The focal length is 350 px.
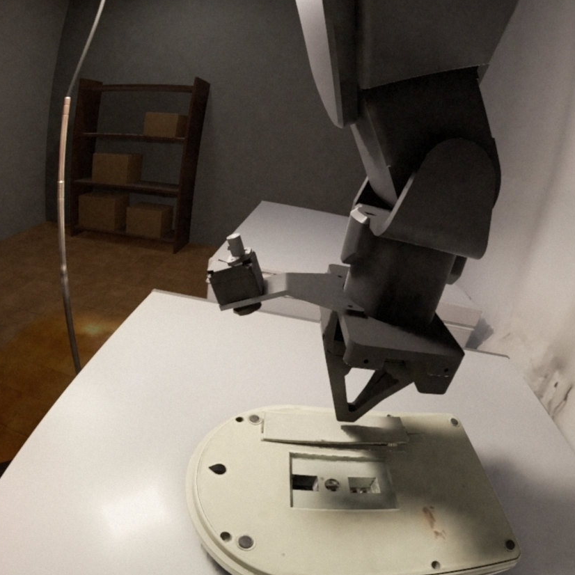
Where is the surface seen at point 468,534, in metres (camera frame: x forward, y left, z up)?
(0.165, -0.119, -0.162)

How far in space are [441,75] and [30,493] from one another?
0.35m

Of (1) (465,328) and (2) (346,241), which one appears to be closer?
(2) (346,241)

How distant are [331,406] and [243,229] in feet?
2.23

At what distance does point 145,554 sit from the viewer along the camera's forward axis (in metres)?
0.16

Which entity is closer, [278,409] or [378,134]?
[378,134]

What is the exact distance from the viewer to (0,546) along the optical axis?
122 millimetres

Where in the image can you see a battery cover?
(294,429)

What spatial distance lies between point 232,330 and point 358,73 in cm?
34.9

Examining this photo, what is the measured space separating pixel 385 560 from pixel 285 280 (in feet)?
0.58

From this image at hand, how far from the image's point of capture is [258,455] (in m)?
0.21

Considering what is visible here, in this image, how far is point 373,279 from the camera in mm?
174

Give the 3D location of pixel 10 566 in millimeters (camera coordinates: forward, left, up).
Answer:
(114, 177, -168)

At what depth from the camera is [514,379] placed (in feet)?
1.38

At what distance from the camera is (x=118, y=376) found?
304 mm

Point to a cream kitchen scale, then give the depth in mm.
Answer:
[419, 498], 193 mm

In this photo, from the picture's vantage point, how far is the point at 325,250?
0.86m

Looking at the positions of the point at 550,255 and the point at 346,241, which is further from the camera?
the point at 550,255

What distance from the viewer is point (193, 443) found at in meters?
0.25
